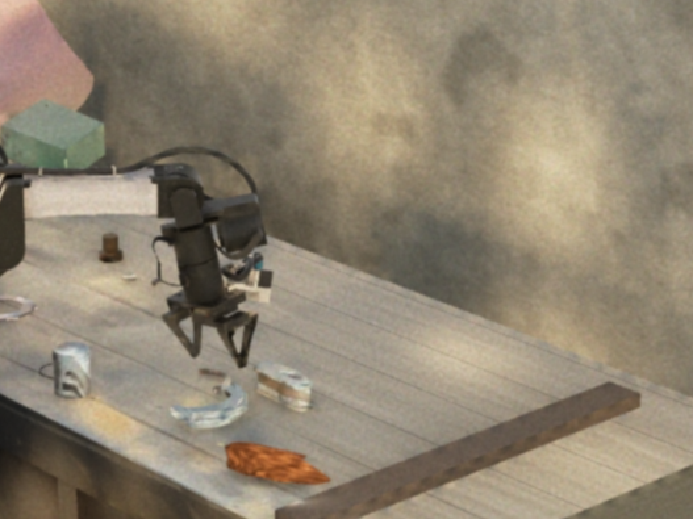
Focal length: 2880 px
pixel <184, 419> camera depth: 4.0 m.
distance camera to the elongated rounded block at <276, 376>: 4.1 m.
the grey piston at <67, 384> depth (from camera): 4.1 m.
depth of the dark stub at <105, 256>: 4.6 m.
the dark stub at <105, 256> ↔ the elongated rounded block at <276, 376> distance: 0.6 m.
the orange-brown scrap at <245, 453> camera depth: 3.8 m.
